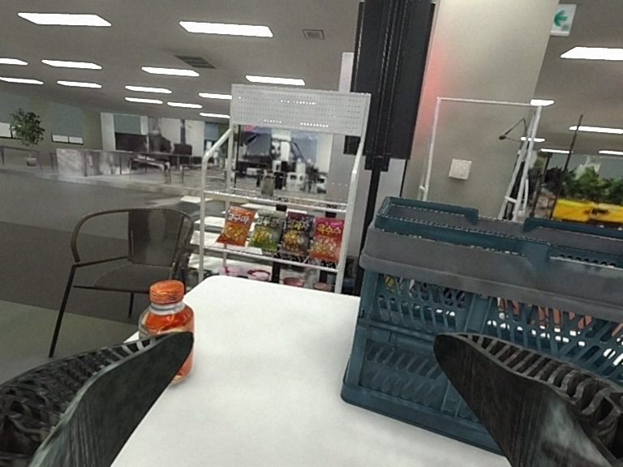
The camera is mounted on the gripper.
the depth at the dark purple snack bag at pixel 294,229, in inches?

58.8 inches

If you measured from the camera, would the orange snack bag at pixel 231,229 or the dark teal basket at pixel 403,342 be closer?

The dark teal basket

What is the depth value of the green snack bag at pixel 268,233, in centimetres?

150.4 centimetres

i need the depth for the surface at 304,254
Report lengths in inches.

58.1 inches

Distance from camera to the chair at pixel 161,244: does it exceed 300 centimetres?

No

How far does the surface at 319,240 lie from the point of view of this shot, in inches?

57.5 inches

